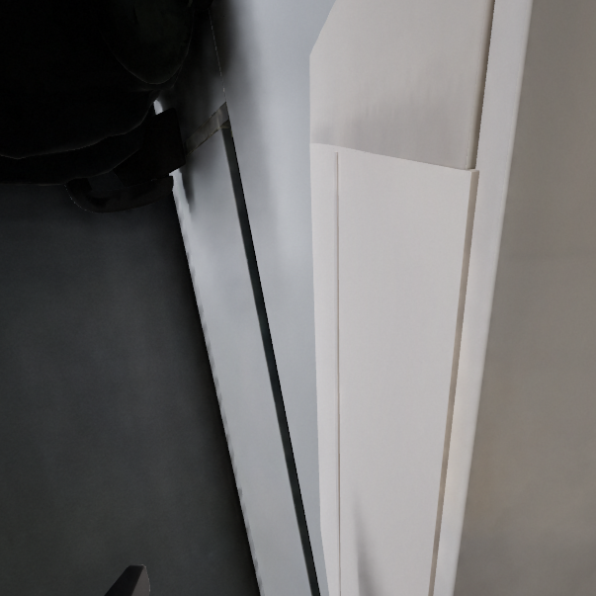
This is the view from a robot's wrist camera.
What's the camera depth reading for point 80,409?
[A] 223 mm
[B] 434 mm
[B]

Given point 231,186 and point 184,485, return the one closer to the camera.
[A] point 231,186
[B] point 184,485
[A]

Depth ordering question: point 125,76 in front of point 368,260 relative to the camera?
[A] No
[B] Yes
[A]

